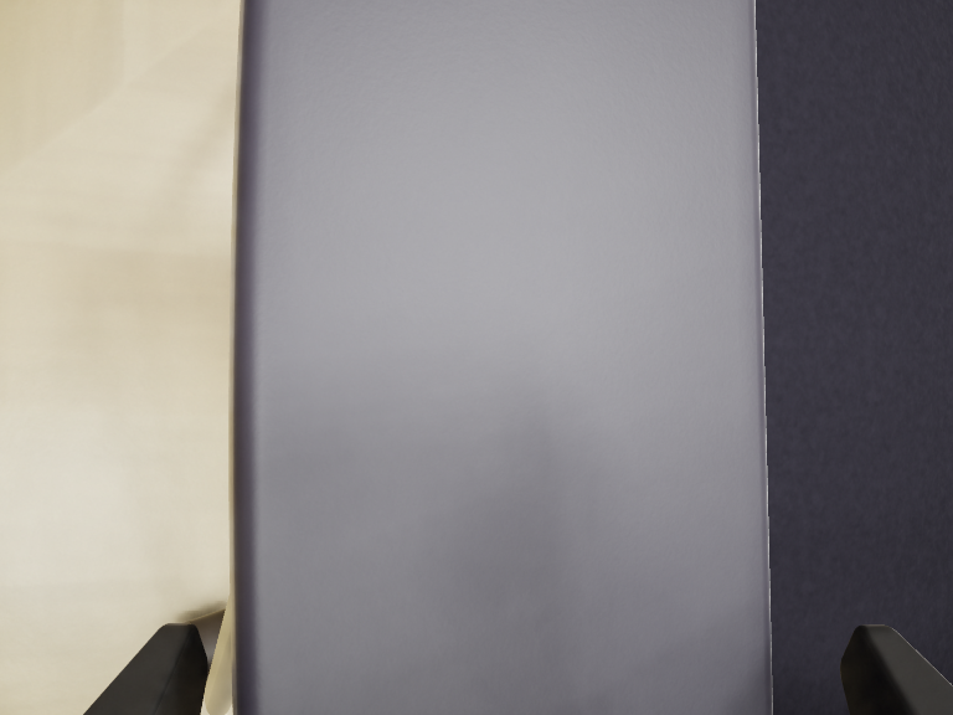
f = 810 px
Q: In this wrist-cam shot, is point (935, 500) on the left or the right side of the fingers?
A: right
Q: Would the gripper still be short of point (295, 25) after advancing 6 cm in the direction it points? (yes/no)
A: no
Q: Is point (295, 25) positioned to the left or right of the gripper in this frame?
A: left
